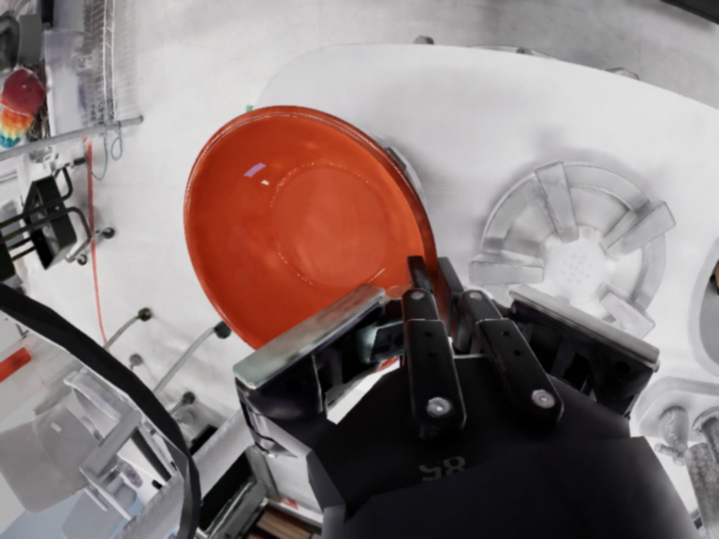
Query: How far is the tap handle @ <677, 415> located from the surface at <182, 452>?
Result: As the crow flies, the tap handle @ <677, 415> to the surface at <182, 452> is 12.7 inches.
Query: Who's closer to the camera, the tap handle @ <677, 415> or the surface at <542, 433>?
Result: Weighing the tap handle @ <677, 415> against the surface at <542, 433> for camera distance, the nearer is the surface at <542, 433>.
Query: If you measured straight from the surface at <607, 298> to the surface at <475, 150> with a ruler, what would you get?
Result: Taking depth into account, the surface at <607, 298> and the surface at <475, 150> are 5.0 inches apart.
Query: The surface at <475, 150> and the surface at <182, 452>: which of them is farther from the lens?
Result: Of the surface at <475, 150> and the surface at <182, 452>, the more remote from the camera is the surface at <475, 150>.
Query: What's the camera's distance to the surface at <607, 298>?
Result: In camera coordinates, the surface at <607, 298> has a depth of 7.4 inches.
